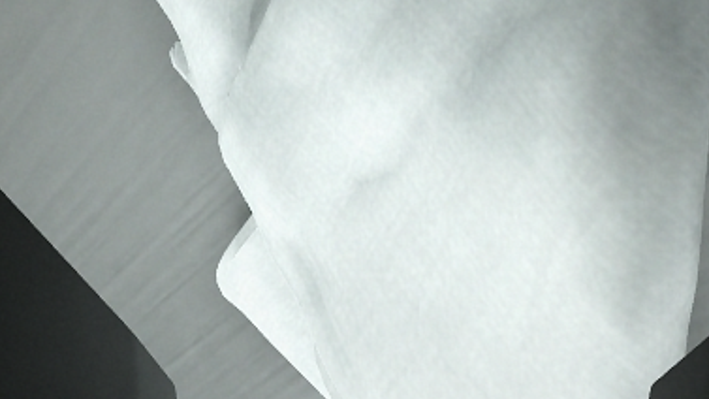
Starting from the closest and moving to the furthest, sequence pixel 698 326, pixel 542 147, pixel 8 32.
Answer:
1. pixel 542 147
2. pixel 698 326
3. pixel 8 32

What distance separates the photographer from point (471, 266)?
117mm

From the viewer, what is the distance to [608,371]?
115mm

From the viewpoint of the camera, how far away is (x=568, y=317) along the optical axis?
0.373 feet

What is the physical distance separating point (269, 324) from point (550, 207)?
9.6 centimetres

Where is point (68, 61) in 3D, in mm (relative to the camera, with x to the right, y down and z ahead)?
(-90, -44, 237)

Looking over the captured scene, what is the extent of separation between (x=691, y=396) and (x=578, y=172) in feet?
0.139

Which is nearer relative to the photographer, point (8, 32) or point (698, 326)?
point (698, 326)

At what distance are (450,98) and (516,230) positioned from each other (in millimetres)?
24

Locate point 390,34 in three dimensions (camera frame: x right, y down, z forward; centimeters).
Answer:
(0.6, -2.8, 12.5)

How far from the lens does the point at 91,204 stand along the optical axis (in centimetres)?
24.6

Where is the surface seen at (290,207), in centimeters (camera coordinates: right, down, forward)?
(-1.2, 0.2, 14.2)

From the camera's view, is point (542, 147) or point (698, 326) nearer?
point (542, 147)

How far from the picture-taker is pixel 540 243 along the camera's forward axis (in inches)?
4.47

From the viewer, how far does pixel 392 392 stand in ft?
0.400

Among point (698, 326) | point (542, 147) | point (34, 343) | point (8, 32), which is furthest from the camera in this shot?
point (8, 32)

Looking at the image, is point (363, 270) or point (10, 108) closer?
point (363, 270)

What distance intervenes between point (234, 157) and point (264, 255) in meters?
0.040

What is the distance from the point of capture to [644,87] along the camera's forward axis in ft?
0.363

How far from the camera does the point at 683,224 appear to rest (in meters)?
0.113

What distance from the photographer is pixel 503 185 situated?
11.5cm

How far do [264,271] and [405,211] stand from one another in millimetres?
69

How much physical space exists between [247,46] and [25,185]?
0.426 feet
